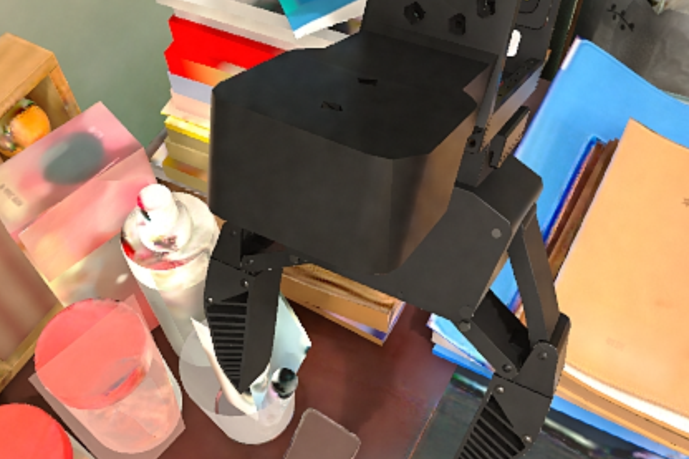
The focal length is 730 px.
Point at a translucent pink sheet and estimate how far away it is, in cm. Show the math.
Position in the image: (128, 423)
Edges: (76, 434), (163, 364)
Apparent size = √((163 − 76)² + (434 − 364)²) = 112 px
True size ≈ 6.6 cm
Depth = focal length × true size ÷ apparent size = 730 × 6.6 ÷ 112 = 43.0 cm
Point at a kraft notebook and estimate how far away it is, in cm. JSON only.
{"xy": [684, 236], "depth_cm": 50.5}
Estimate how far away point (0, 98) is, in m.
0.439
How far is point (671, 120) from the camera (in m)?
0.619
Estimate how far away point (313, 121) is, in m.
0.143
